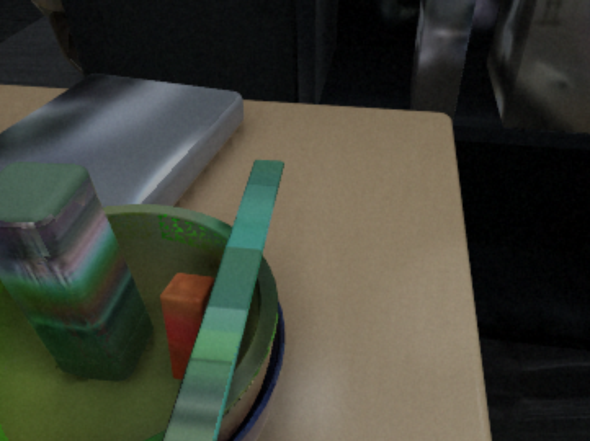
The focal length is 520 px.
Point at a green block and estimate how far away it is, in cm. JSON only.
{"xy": [62, 249], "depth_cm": 19.0}
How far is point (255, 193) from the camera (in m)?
0.26
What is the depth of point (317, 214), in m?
0.36
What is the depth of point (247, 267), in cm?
22.0
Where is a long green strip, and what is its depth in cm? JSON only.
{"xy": [241, 252], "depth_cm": 22.7}
